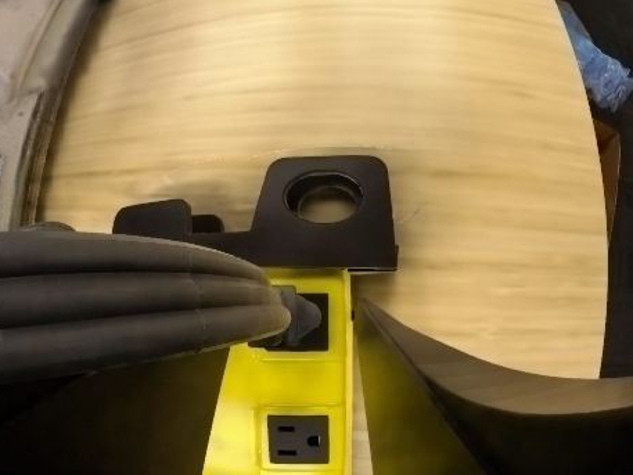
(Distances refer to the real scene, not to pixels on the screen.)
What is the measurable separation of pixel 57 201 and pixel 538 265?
1.213 feet

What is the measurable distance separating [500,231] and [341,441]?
141mm

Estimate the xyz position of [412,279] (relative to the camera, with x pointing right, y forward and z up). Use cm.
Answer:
(5.3, 18.1, -2.3)

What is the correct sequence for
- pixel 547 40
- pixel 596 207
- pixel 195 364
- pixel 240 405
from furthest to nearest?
pixel 547 40 → pixel 596 207 → pixel 240 405 → pixel 195 364

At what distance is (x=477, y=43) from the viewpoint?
0.637 ft

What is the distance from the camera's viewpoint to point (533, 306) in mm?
165

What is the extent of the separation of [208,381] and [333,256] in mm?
79

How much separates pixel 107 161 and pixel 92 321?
0.899ft

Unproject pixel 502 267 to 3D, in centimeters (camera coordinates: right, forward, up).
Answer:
(10.5, 17.2, -1.7)

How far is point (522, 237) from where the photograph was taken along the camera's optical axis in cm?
17.2

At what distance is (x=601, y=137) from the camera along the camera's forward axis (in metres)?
0.793

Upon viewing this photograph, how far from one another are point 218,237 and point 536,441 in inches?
5.83

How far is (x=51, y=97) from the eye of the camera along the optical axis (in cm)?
23.4

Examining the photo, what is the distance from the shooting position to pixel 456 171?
0.185 meters

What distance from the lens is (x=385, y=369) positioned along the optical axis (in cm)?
6.2

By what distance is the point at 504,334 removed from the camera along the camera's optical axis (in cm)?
16.6

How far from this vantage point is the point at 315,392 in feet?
0.470

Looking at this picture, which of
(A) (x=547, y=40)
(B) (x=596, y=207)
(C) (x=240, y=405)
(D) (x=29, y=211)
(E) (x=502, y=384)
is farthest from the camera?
(D) (x=29, y=211)

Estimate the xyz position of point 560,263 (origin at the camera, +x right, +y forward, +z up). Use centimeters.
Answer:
(14.5, 16.5, -1.5)

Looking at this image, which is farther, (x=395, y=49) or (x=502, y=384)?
(x=395, y=49)

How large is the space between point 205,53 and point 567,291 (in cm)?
30.4

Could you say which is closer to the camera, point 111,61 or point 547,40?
point 547,40

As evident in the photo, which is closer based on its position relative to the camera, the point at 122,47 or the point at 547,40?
the point at 547,40
